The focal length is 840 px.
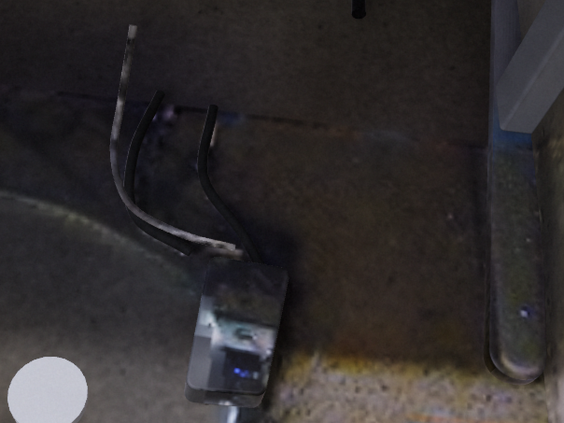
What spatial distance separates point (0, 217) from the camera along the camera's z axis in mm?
1027

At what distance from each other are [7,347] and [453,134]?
662 millimetres

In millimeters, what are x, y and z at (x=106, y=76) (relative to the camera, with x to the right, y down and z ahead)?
(-242, -187, 1157)

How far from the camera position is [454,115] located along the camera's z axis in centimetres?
121.1

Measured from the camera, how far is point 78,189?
106.2 cm

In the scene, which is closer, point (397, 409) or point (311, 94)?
point (397, 409)

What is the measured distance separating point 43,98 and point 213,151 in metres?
0.240

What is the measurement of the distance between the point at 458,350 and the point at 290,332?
0.208 meters

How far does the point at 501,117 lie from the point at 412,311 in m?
0.315

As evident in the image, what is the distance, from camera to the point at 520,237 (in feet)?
3.554

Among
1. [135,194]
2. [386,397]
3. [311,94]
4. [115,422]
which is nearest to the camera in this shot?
[115,422]

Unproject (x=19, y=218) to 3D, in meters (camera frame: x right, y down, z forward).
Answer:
(-0.324, 0.009, 1.029)

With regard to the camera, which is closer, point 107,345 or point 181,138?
point 107,345

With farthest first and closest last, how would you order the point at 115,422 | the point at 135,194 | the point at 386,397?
1. the point at 135,194
2. the point at 386,397
3. the point at 115,422

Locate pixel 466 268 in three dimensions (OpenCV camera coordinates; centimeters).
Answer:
(23.9, 7.4, 108.6)

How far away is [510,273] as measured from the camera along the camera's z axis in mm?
1055

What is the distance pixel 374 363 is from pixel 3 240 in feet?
1.550

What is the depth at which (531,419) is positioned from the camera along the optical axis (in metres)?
0.995

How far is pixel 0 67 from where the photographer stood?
1138 millimetres

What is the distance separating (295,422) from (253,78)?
494 mm

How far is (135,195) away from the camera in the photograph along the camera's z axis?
106.9 cm

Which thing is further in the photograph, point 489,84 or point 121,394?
point 489,84

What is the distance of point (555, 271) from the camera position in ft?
3.400
